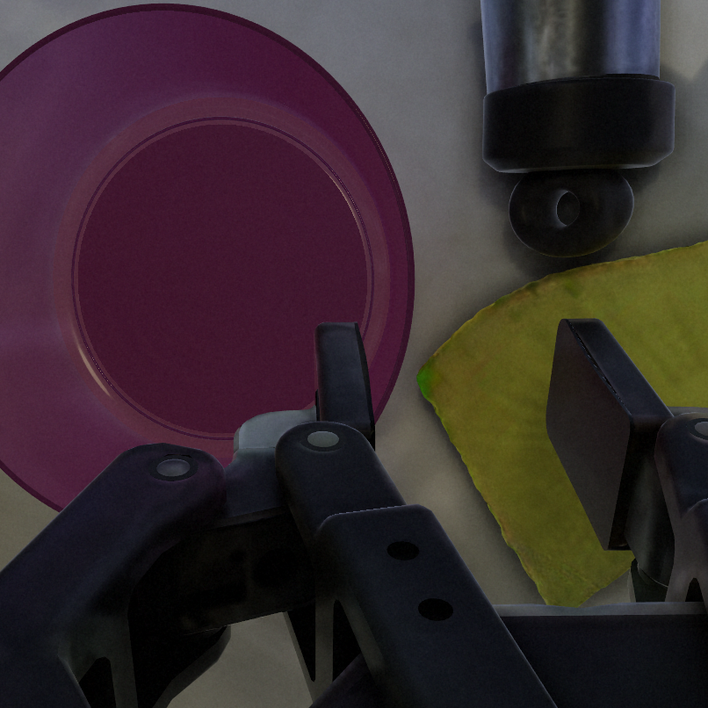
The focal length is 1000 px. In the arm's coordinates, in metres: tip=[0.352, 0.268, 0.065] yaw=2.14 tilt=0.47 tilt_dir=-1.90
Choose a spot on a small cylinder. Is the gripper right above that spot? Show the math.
Small cylinder: pixel (602, 79)
Going straight down, the gripper lands at: (490, 348)
Error right in the picture ≈ 0.023 m
Error up in the picture ≈ 0.056 m
Picture right, in the arm's axes = (cos(yaw), sin(yaw)) = (cos(2.14), sin(2.14)) = (-0.539, 0.842)
Picture up, in the arm's axes = (-sin(yaw), cos(yaw)) = (-0.842, -0.539)
Move = error right × picture right + error up × picture up = 0.023 × (-0.539, 0.842) + 0.056 × (-0.842, -0.539) = (-0.060, -0.011) m
Target = tip + move = (0.352, 0.268) + (-0.060, -0.011) = (0.292, 0.257) m
Distance to move = √((-0.060)² + (-0.011)²) = 0.061 m
Lined up (within 0.02 m)? 0.061 ≥ 0.02, so no
